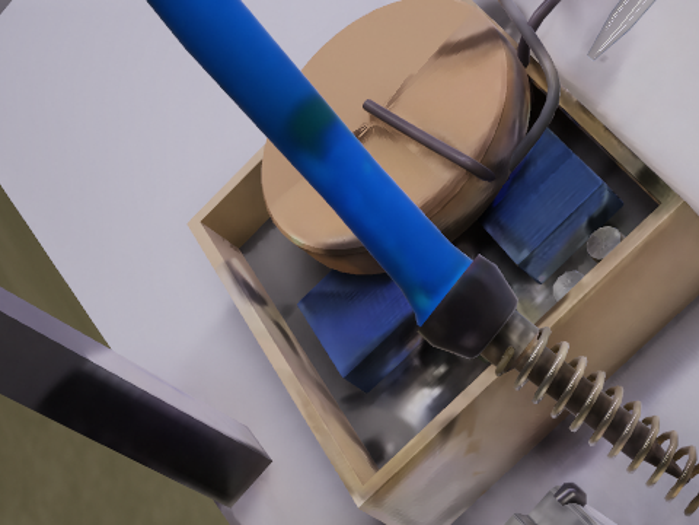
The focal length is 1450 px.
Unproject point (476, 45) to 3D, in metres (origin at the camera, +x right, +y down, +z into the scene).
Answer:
(0.032, -0.054, 0.363)

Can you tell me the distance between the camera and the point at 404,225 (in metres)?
0.288

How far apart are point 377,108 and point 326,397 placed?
75 millimetres

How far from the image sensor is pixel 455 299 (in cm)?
28.9

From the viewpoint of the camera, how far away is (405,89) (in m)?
0.372

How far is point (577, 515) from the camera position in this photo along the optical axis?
0.922 feet

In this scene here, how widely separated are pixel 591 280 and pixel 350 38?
0.351 ft

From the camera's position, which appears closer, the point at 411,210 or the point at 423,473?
the point at 411,210

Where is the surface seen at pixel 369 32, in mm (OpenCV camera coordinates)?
(5, -62, 390)

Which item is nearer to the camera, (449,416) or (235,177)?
(449,416)

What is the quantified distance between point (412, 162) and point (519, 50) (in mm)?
40

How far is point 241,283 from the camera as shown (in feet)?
1.306

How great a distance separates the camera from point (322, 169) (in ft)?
0.933

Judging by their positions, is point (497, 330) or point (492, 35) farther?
point (492, 35)

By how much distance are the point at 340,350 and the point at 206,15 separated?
12.3 cm

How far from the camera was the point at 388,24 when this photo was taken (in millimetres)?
387

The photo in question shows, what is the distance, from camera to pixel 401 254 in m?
0.289
